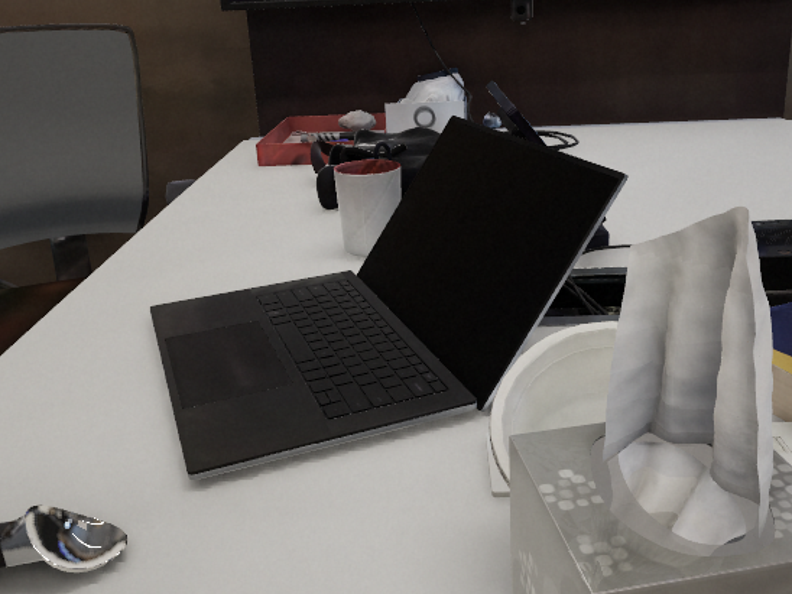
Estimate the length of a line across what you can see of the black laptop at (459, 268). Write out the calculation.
Real span ~ 40.3 cm
Endpoints: (180, 446), (614, 170)
Span in pixels = sqrt((614 - 180)**2 + (446 - 170)**2) = 514 px
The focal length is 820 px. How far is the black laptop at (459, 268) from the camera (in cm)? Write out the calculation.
Distance from the camera = focal length * real span / span in pixels = 820 * 40.3 / 514 = 64.3 cm
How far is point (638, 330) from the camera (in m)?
0.34
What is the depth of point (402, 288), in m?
0.86
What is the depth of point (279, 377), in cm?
70.7
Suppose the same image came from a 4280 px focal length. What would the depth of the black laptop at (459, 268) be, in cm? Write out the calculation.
Distance from the camera = focal length * real span / span in pixels = 4280 * 40.3 / 514 = 335.6 cm
